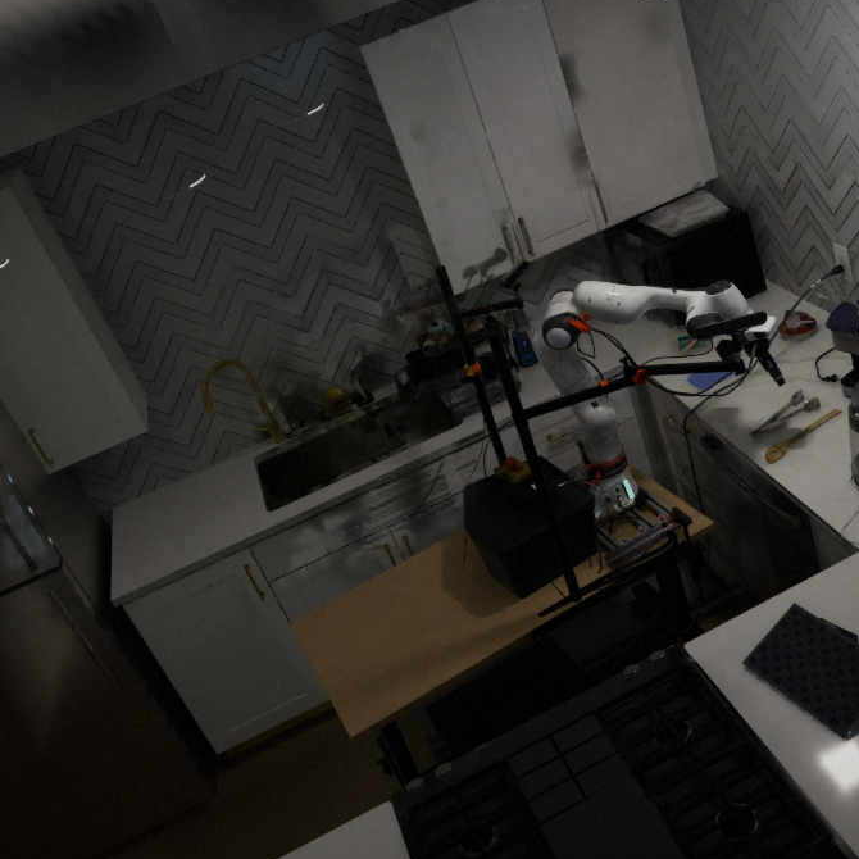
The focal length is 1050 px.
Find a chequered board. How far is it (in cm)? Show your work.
Location: (841, 698)
Opposite edges: (795, 702), (849, 630)
Apparent span = √((849 - 795)² + (702 - 630)²) = 90 px
Actual span ≈ 20.2 cm
Depth = focal length · actual span / apparent span = 1050 · 20.2 / 90 = 235.7 cm
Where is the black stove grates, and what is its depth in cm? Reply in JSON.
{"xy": [546, 854], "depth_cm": 209.5}
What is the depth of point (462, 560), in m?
3.346
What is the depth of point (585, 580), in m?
3.094
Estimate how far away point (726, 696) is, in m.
2.335
